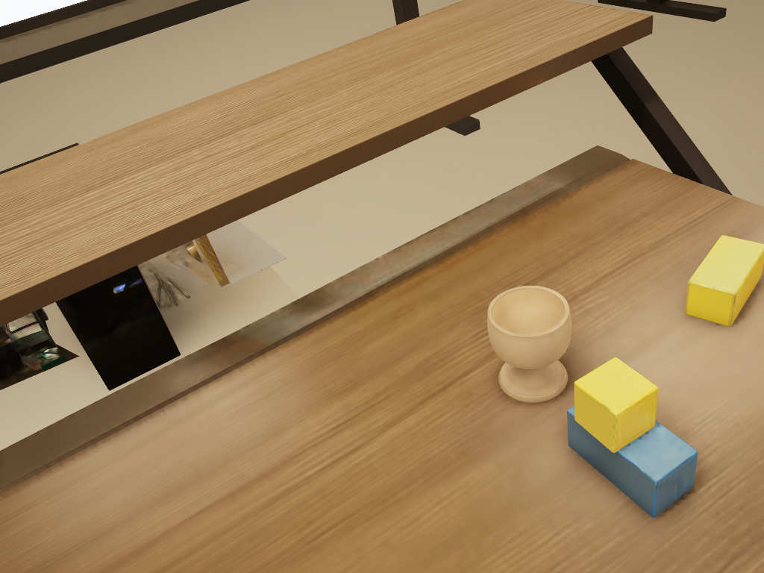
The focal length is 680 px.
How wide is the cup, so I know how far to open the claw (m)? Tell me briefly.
About 0.045 meters.

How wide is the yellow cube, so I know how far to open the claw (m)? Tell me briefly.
About 0.043 meters.

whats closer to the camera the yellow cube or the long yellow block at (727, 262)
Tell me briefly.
The yellow cube, it seems.

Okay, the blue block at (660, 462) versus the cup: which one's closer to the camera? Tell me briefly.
Closer: the blue block

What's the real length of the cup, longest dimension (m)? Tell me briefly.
Somewhere around 0.072 meters.

